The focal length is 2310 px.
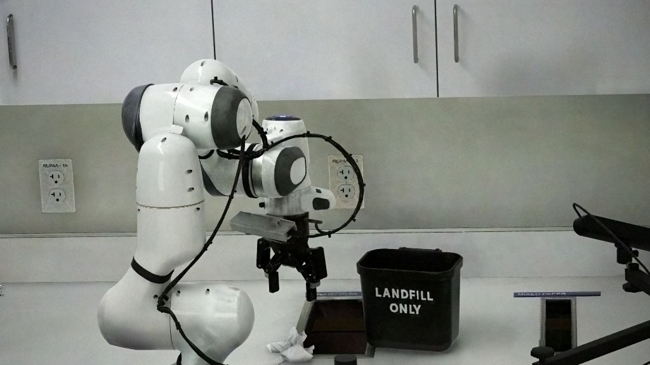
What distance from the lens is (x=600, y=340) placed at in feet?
11.225

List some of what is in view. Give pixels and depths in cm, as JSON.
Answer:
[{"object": "black landfill bin", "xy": [423, 285], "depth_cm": 427.4}]

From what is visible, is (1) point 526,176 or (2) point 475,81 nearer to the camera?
(2) point 475,81

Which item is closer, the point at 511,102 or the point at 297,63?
the point at 297,63

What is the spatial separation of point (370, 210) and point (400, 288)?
0.479 metres

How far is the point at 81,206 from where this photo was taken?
4.801 metres

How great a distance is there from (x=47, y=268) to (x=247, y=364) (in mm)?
690

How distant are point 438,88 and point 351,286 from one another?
1.875 ft

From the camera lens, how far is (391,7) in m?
4.296

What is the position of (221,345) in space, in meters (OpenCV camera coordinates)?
(-0.167, 0.264, 3.725)

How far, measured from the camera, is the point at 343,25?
431.3 cm

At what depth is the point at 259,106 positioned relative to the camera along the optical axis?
470.5 centimetres

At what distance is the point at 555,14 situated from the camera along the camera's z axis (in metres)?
4.271

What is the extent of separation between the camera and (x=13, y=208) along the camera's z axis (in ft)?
15.798

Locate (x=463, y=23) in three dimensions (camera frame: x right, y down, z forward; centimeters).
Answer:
(25.8, -29.6, 429.2)

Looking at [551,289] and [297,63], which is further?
[551,289]

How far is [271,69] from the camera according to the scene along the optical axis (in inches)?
171.26

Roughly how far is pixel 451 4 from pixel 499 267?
68.2 cm
